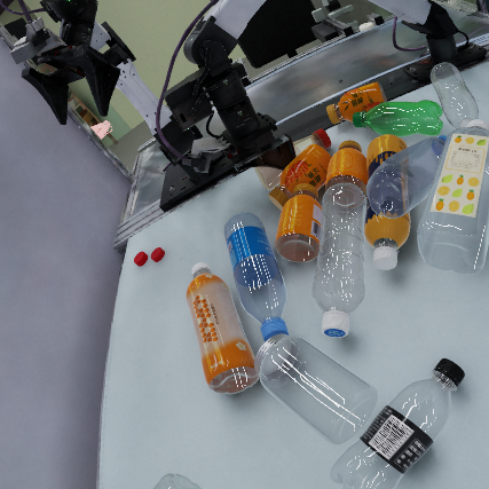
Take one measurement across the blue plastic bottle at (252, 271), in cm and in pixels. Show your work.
Real size ≈ 6.2 cm
Edge pixels: (234, 277), (278, 263)
Apparent size = √((278 − 234)² + (277 − 263)²) = 46 px
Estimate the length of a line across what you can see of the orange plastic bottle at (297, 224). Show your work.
Real size ≈ 5.9 cm
Edge pixels: (278, 223), (320, 227)
Apparent size = √((320 − 278)² + (227 − 223)²) = 42 px
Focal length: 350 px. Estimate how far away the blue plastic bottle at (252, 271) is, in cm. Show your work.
Distance = focal length × real size ÷ apparent size = 350 × 6.2 ÷ 46 = 47.2 cm
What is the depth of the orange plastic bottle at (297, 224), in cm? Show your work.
Distance = focal length × real size ÷ apparent size = 350 × 5.9 ÷ 42 = 49.2 cm
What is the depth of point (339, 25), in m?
1.020
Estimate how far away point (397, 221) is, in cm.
40.5
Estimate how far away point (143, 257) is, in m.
0.713
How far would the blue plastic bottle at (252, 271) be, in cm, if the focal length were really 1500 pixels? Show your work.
Distance = focal length × real size ÷ apparent size = 1500 × 6.2 ÷ 46 = 202.2 cm
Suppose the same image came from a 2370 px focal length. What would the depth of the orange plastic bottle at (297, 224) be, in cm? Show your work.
Distance = focal length × real size ÷ apparent size = 2370 × 5.9 ÷ 42 = 332.9 cm
